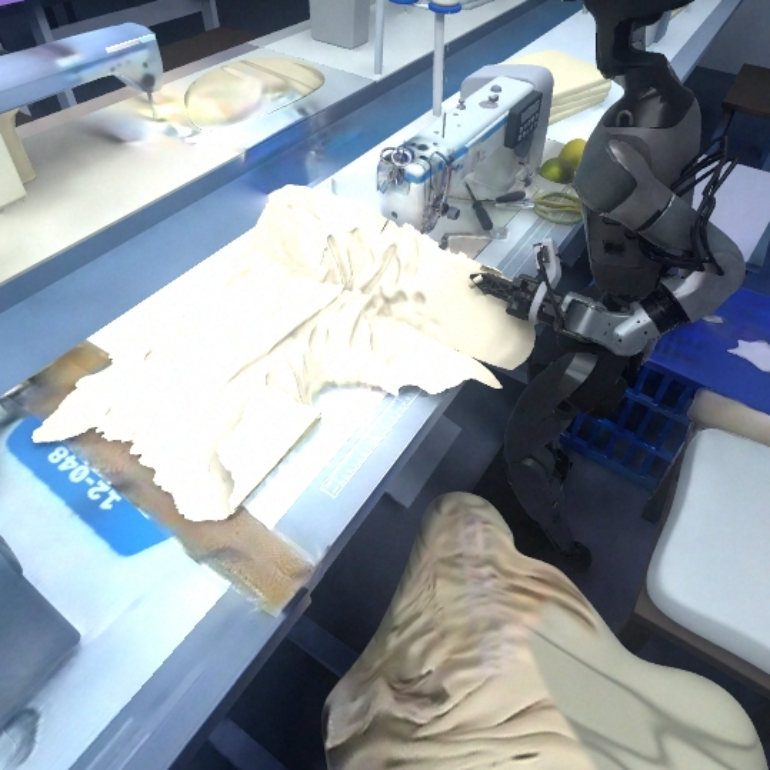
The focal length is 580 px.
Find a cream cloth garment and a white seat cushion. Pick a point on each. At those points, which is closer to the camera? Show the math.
Cream cloth garment: at (220, 366), depth ≈ 78.8 cm
White seat cushion: at (739, 536), depth ≈ 98.6 cm
Compare the depths: 78.8 < 98.6
Closer: cream cloth garment
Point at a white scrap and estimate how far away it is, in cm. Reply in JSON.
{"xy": [746, 350], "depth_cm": 136.4}
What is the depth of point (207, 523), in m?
0.682
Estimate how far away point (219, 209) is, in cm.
126.9
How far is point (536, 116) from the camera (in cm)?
114.7
